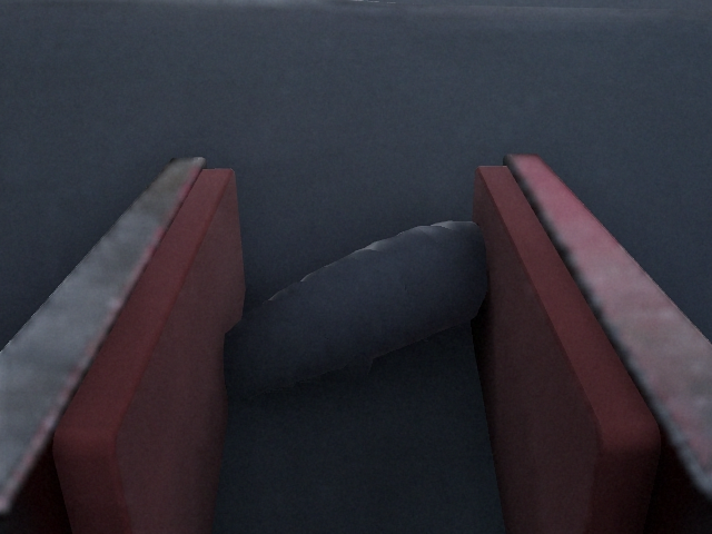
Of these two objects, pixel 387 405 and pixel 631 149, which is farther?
pixel 631 149

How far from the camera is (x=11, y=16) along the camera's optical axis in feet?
0.33

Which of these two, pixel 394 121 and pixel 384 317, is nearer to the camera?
pixel 384 317

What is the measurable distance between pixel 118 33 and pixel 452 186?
53 mm

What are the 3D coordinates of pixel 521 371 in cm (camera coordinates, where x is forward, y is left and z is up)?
(5.3, -1.2, -0.8)

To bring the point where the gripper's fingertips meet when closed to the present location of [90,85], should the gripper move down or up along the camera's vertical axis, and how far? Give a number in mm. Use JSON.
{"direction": "up", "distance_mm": 24}

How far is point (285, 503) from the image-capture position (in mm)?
61

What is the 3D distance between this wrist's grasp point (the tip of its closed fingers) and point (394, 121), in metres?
0.03

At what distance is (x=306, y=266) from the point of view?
0.08 meters

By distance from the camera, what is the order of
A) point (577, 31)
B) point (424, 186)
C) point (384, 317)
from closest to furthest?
1. point (384, 317)
2. point (424, 186)
3. point (577, 31)

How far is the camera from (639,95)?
10.5cm

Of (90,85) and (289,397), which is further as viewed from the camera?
(90,85)

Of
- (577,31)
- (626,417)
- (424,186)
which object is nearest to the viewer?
(626,417)

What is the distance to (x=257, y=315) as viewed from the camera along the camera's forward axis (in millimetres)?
64

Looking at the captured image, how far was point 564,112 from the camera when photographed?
100mm

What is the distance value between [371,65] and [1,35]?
0.166ft

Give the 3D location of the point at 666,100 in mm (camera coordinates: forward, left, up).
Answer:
(105, -45, 24)

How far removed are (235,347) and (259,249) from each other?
0.80 inches

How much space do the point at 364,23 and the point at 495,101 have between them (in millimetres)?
25

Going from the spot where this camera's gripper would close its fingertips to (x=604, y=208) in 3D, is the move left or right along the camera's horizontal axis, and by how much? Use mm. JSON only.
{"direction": "right", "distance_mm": 30}

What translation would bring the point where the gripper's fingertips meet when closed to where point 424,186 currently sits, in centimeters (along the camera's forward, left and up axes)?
(1.0, -0.8, 1.0)

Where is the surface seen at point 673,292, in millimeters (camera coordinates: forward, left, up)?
(82, -36, -3)

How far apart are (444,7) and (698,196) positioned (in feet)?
0.16

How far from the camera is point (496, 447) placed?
2.46 inches

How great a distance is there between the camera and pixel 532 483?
0.163 ft

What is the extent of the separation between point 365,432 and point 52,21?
0.247ft

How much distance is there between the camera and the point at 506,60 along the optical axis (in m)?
0.11
